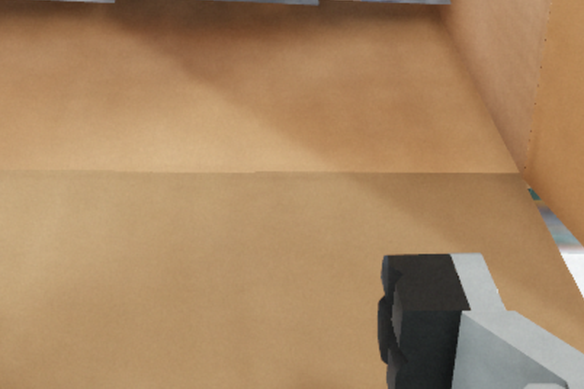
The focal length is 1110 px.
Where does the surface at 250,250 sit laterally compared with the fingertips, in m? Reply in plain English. About 0.029 m right.
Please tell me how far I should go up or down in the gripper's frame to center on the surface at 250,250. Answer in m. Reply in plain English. Move the gripper 0.109 m down.
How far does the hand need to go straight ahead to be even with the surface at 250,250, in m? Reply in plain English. Still 0.177 m.
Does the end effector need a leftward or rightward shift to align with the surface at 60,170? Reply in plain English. Left, judging by the image.
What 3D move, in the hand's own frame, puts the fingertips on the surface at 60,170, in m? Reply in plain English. Move the gripper 0.043 m left, 0.109 m down and 0.233 m forward.
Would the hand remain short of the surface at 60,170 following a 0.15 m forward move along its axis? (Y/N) Y
